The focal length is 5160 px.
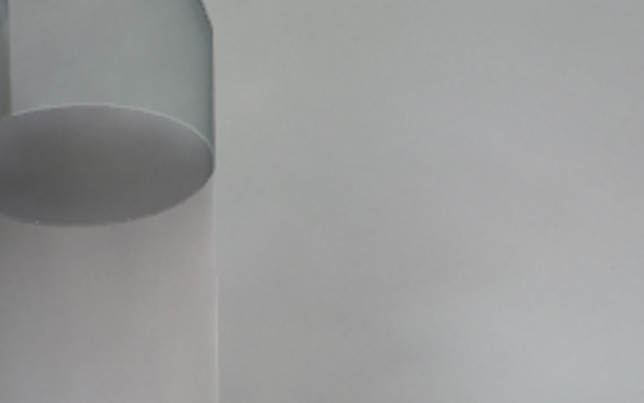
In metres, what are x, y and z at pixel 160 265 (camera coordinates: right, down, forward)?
(-0.039, 0.016, 1.248)

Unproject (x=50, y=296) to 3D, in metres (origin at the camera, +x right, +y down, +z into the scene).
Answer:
(-0.066, 0.023, 1.245)

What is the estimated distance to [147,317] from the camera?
4.108 ft

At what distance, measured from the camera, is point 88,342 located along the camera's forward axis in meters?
1.250

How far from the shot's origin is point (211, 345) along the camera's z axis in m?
1.278

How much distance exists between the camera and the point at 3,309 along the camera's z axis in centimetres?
125.2

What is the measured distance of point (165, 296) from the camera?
1.253 meters

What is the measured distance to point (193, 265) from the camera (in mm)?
1258

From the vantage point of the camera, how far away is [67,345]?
1.250 m

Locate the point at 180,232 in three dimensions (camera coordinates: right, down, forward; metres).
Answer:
(-0.034, 0.007, 1.249)

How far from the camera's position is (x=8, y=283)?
1.248m

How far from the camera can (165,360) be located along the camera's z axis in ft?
4.136
